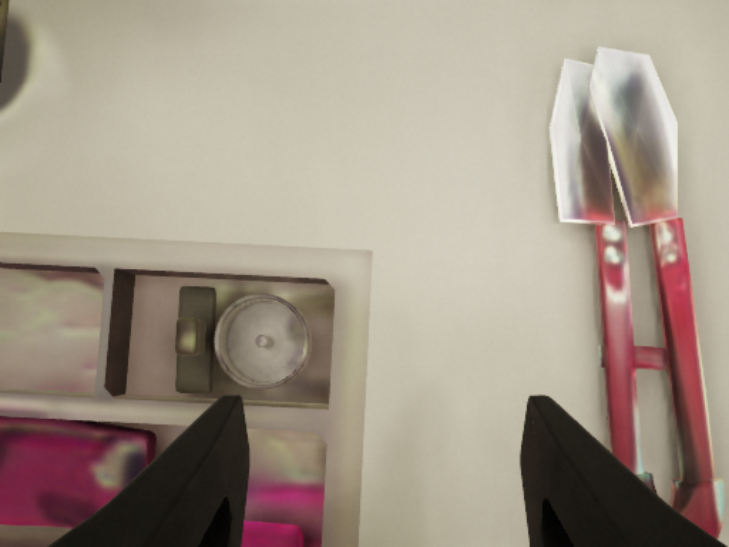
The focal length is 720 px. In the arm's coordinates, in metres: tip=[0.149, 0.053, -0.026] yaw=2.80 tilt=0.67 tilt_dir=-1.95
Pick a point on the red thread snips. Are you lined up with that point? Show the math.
Red thread snips: at (630, 116)
Going straight down, the gripper lands at: (377, 401)
Error right in the image ~ 0.056 m
Error up in the image ~ 0.062 m
Image right, in the arm's axes = (cos(yaw), sin(yaw)) = (cos(2.80), sin(2.80)) = (-0.942, 0.335)
Image up, in the arm's axes = (-sin(yaw), cos(yaw)) = (-0.335, -0.942)
Move = error right * image right + error up * image up = 0.056 * (-0.942, 0.335) + 0.062 * (-0.335, -0.942) = (-0.074, -0.040) m
Goal = tip + move = (0.149, 0.053) + (-0.074, -0.040) = (0.075, 0.013) m
Distance to move = sqrt((-0.074)**2 + (-0.040)**2) = 0.084 m
Lined up (within 0.02 m)? 0.084 >= 0.02, so no
